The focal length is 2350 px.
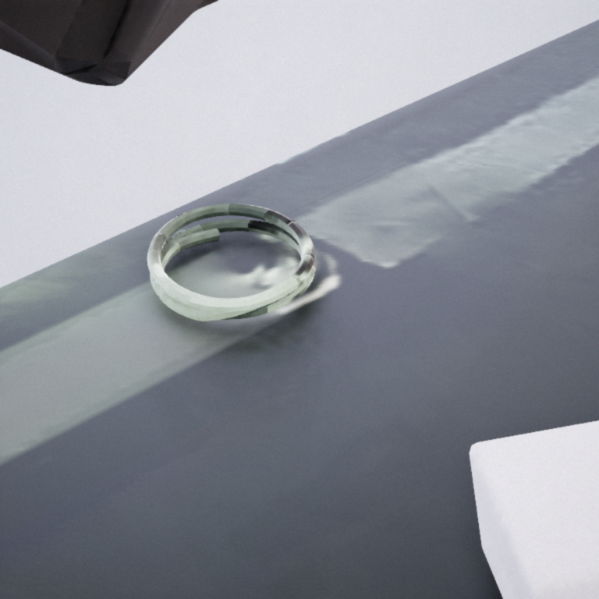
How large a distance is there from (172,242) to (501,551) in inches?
9.64

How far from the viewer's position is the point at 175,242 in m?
0.62

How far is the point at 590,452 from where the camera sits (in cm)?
39.9

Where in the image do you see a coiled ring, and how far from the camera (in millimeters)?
[282,231], 611 millimeters

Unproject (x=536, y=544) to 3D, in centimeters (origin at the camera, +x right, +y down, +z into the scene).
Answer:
(3.7, 3.8, 36.8)

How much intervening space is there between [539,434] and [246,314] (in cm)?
15.9

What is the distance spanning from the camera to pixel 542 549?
366 millimetres

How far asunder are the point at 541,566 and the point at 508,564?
0.02 m

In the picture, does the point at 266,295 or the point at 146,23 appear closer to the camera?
the point at 146,23

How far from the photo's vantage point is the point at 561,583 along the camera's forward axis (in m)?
0.36

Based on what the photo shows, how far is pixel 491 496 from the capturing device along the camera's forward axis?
390 millimetres

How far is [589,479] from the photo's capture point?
0.39m

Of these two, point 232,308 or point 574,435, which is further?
point 232,308

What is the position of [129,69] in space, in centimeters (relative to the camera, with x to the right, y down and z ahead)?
(-2.1, -2.8, 28.5)

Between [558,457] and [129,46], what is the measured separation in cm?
14.5

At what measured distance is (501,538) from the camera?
15.10 inches

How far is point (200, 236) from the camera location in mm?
621

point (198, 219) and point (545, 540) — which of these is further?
point (198, 219)
